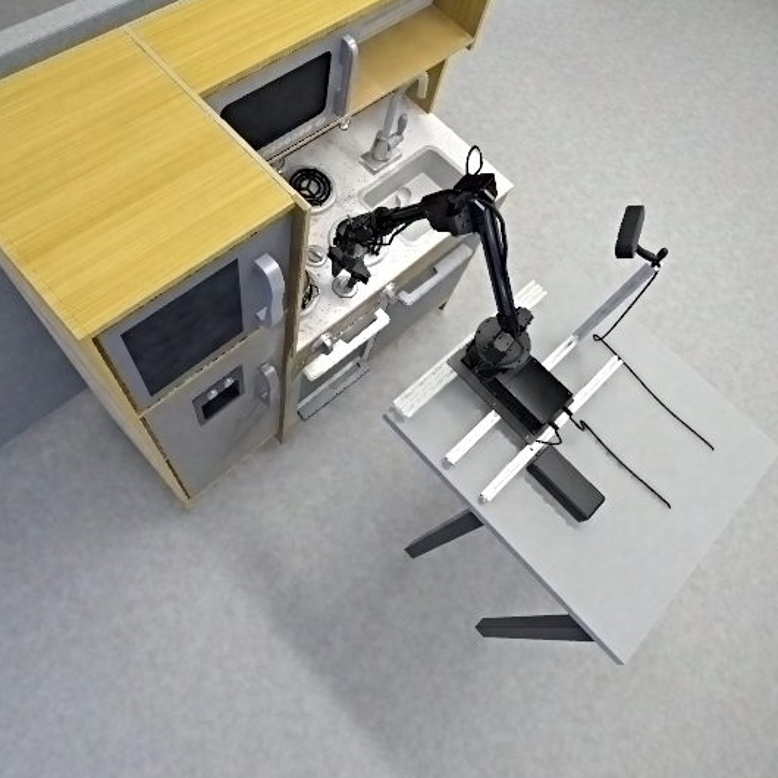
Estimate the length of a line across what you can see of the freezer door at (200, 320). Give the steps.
True size ≈ 28.5 cm
Endpoints: (118, 374), (289, 263)
Size in the image = √((289 - 118)² + (374 - 263)²) = 204 px
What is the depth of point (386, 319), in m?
1.379
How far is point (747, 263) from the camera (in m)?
2.225
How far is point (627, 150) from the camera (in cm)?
237.1
